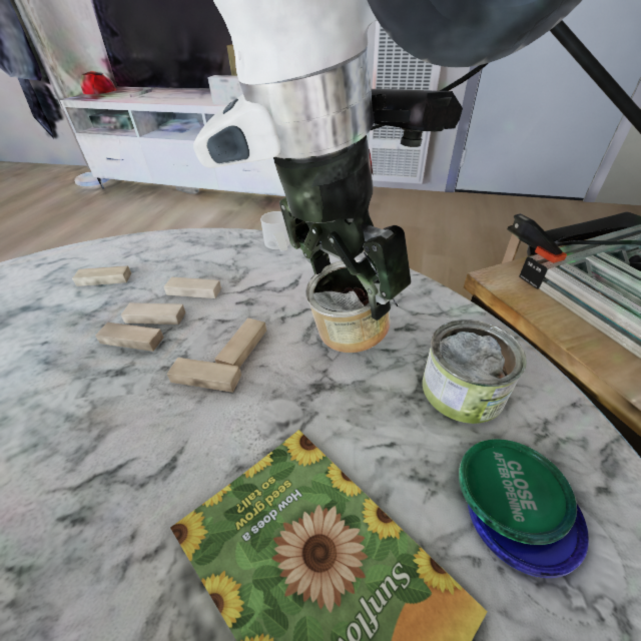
Input: what is distance of the green plastic can lid @ 494,486 to the camera
I need it in meters.
Output: ~0.299 meters
Input: For this image, determine the depth of the surface at 213,147. I need it in meters.
Output: ~0.255 meters
Input: Which is closest to the camera between the green label metal can @ 459,386 and the surface at 146,362?
Output: The green label metal can @ 459,386
Input: I want to know how far the wooden block @ 180,375 is from the camera. I need it in meters.
Output: ~0.393 meters
